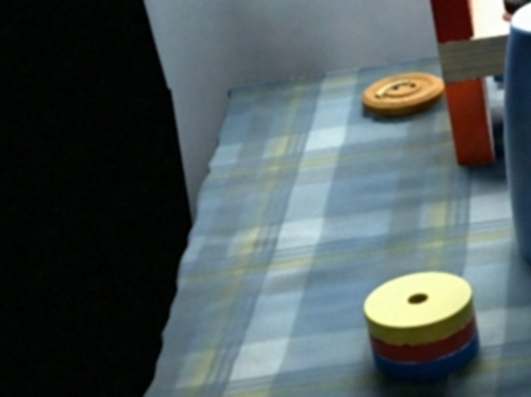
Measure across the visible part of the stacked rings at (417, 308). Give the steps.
True size ≈ 4.3 cm
Endpoints: (365, 319), (472, 297)
Apparent size = √((472 - 365)² + (319 - 297)²) = 109 px
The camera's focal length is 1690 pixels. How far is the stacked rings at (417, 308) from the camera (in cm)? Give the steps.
Depth = focal length × true size / apparent size = 1690 × 4.3 / 109 = 66.7 cm
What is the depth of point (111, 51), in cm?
114.1
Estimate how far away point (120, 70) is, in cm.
114.6
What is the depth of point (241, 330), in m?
0.71
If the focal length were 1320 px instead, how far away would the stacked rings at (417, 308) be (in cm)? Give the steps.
Depth = focal length × true size / apparent size = 1320 × 4.3 / 109 = 52.1 cm
